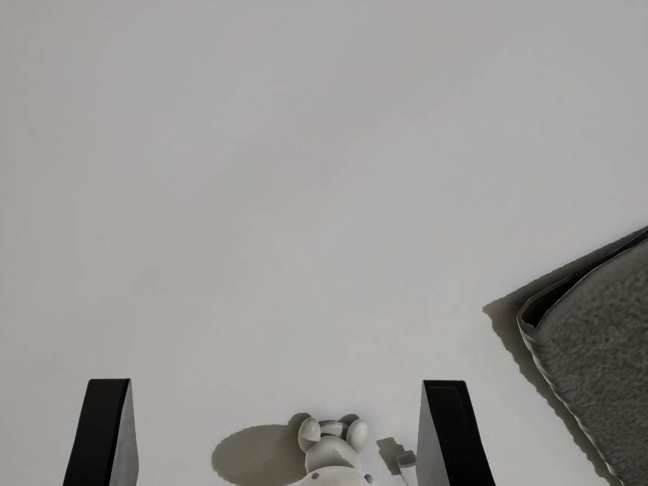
**Question:** The gripper needs to line up with pixel column 437, row 213; what side-to-side move does that take? I need it in cm.
**Answer:** 6.5 to the right

**Question:** The gripper needs to line up with pixel column 27, row 194; what side-to-side move does that take? I need it in cm.
**Answer:** 8.9 to the left

**Question:** Along the gripper's forward direction, how far do the fingertips have left to pixel column 437, row 213? I need it in cm. Just the number.
**Answer:** 18.1

**Question:** Along the gripper's pointing direction, would pixel column 27, row 194 lie beyond a 8 centimeters advance? Write 1 for yes and 0 for no.
**Answer:** 1

